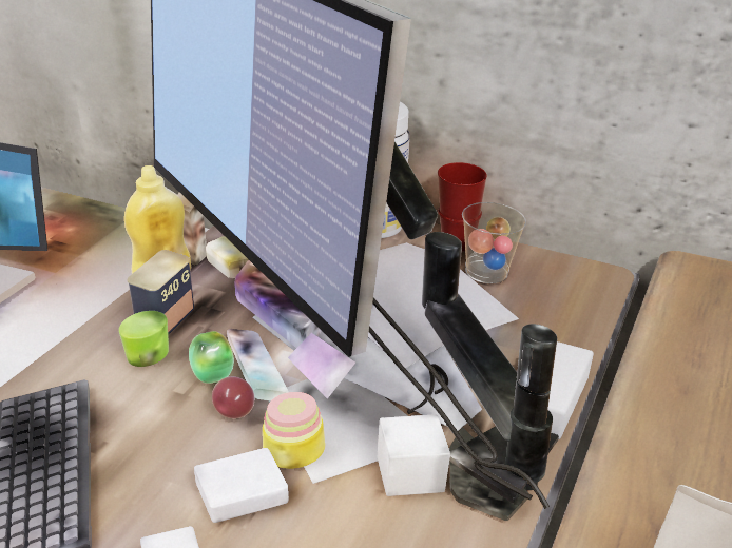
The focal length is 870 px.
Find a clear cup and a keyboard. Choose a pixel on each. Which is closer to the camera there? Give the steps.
Clear cup: pixel (502, 247), depth ≈ 130.2 cm
Keyboard: pixel (58, 445), depth ≈ 104.6 cm
Compare the depths: 104.6 < 130.2
Closer to the camera: keyboard
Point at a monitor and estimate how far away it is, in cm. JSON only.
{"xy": [229, 138], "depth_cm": 117.0}
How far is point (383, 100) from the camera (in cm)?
85.2
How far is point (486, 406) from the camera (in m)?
1.016
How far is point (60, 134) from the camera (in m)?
1.816
